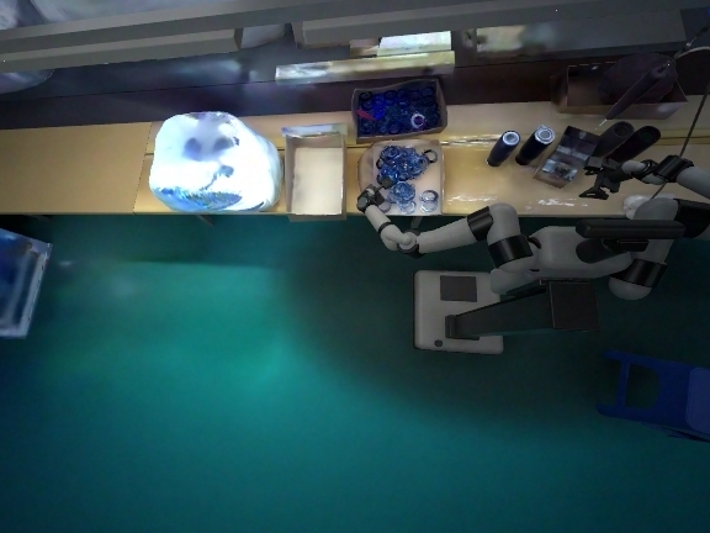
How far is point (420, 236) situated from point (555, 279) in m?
0.378

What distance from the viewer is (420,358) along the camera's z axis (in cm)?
208.5

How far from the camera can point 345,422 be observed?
6.553 feet

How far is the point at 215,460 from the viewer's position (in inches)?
76.41

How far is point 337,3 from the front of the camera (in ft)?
2.454

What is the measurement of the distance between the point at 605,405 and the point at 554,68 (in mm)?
1785

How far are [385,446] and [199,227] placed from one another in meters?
2.013

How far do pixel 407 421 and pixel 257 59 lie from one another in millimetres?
2332

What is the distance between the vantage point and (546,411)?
6.611 ft

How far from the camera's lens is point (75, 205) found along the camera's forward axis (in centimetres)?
157.4

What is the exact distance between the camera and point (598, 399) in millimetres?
2031

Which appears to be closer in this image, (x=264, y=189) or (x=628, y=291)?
(x=628, y=291)

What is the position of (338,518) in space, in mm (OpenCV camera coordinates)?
(-119, 1497, 1876)

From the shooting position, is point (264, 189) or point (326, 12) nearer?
point (326, 12)

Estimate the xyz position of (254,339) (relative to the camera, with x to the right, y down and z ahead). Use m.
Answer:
(-0.720, 0.513, 2.117)

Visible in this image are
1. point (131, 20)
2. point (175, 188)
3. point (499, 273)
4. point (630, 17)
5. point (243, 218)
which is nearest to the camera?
point (131, 20)

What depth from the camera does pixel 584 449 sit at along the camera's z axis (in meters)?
1.970
